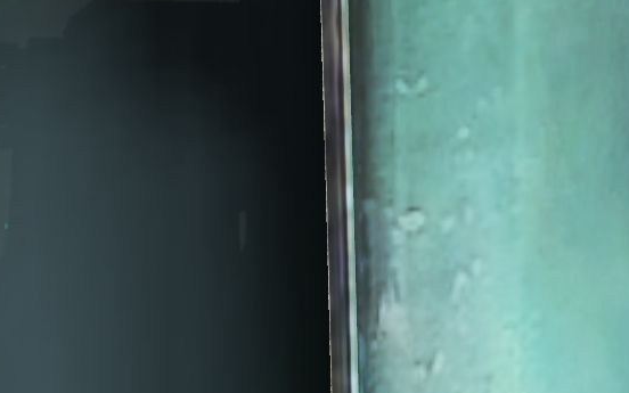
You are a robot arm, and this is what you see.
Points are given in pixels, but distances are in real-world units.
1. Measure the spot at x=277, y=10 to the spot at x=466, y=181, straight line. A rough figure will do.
3 cm.
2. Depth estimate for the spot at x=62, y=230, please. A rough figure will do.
17 cm.
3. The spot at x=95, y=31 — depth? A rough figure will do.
17 cm.
